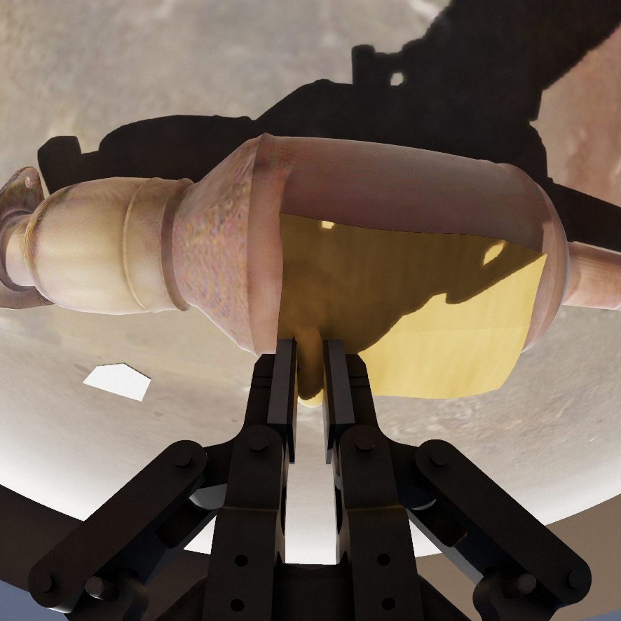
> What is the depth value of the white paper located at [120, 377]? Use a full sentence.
From the lens, the white paper located at [120, 377] is about 15.1 inches away.
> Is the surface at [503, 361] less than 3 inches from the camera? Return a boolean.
False
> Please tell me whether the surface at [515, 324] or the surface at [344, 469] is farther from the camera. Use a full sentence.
Between the surface at [515, 324] and the surface at [344, 469], the object deeper in the scene is the surface at [515, 324].
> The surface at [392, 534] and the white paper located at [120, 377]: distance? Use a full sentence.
From the surface at [392, 534] to the white paper located at [120, 377] it is 16.8 inches.
